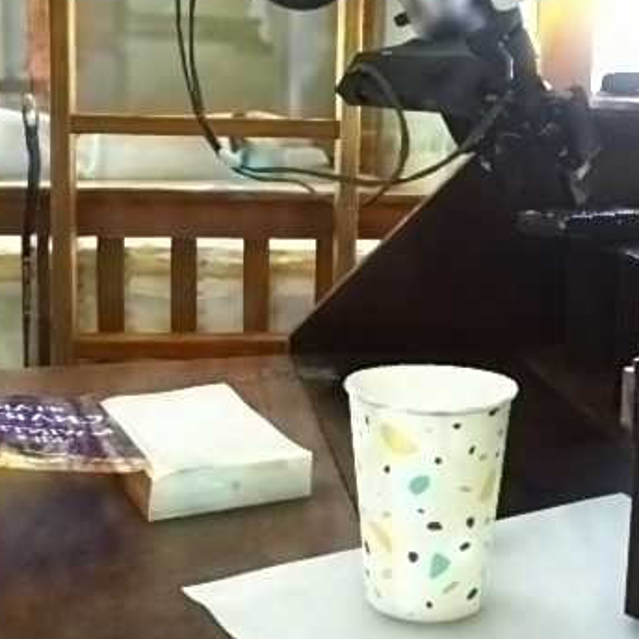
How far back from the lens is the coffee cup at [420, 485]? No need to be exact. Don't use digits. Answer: fifty-six centimetres
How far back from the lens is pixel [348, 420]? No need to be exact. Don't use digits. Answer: ninety-four centimetres
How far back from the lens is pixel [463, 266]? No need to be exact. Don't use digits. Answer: one hundred eighteen centimetres
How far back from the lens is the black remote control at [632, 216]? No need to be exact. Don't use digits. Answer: one hundred centimetres
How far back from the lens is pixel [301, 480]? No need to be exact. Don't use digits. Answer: seventy-six centimetres
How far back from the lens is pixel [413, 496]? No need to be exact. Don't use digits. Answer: fifty-six centimetres
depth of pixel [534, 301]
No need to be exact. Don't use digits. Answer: one hundred nineteen centimetres
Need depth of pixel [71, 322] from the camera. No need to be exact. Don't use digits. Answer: one hundred fifty-six centimetres
